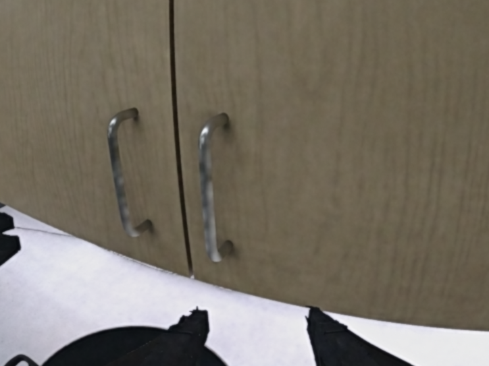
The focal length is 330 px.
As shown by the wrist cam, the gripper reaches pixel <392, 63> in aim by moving up.
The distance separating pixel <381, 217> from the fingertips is 111 millimetres.
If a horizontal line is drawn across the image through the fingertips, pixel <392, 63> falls above it.
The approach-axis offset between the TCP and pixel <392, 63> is 69 millimetres.
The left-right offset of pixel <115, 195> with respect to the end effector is 131 millimetres left.
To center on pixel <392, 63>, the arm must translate right.
